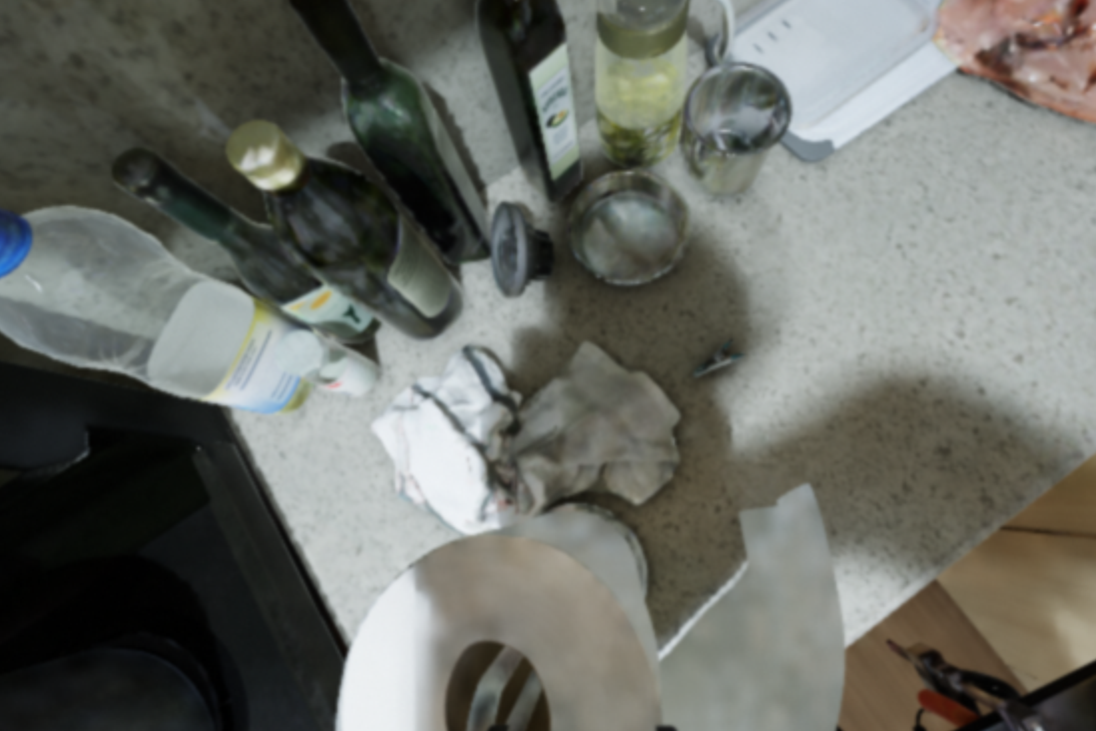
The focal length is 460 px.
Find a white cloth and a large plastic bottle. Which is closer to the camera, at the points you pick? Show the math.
White cloth: pixel (486, 482), depth ≈ 43.1 cm
Large plastic bottle: pixel (200, 348), depth ≈ 37.0 cm
Comparison: 37.0 < 43.1
Closer to the camera: large plastic bottle
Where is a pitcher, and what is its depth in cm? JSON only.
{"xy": [651, 116], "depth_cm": 45.5}
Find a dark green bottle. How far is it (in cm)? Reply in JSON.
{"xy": [450, 212], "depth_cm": 43.0}
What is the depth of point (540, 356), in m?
0.50
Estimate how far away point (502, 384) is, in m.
0.47
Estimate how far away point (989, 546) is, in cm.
85.5
